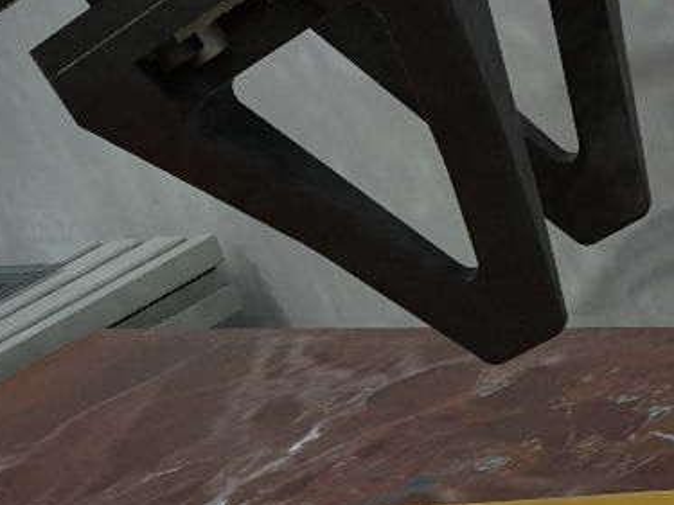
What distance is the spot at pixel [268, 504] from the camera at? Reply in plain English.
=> It's roughly 0.490 metres from the lens.
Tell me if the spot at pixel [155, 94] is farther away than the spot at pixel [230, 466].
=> no
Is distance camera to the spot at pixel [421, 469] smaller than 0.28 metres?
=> no
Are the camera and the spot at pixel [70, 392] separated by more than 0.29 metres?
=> yes
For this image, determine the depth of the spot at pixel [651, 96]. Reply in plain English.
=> It's about 0.577 metres away.
